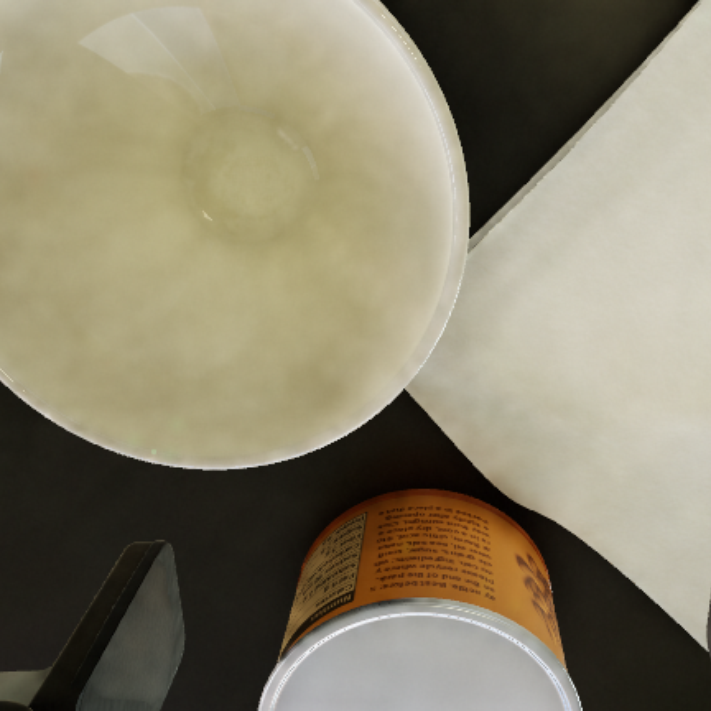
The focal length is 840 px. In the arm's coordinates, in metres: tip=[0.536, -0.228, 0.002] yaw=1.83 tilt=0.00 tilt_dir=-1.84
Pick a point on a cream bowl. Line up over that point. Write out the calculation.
Cream bowl: at (275, 288)
Going straight down, the gripper lands at: (443, 353)
Error right in the picture ≈ -0.045 m
Error up in the picture ≈ 0.022 m
Picture right, in the arm's axes = (cos(yaw), sin(yaw)) = (cos(1.83), sin(1.83)) = (-0.256, 0.967)
Picture up, in the arm's axes = (-sin(yaw), cos(yaw)) = (-0.967, -0.256)
Move = error right × picture right + error up × picture up = -0.045 × (-0.256, 0.967) + 0.022 × (-0.967, -0.256) = (-0.010, -0.049) m
Goal = tip + move = (0.536, -0.228) + (-0.010, -0.049) = (0.526, -0.277) m
Distance to move = √((-0.010)² + (-0.049)²) = 0.050 m
Lined up before moving (within 0.02 m)? 0.050 ≥ 0.02, so no
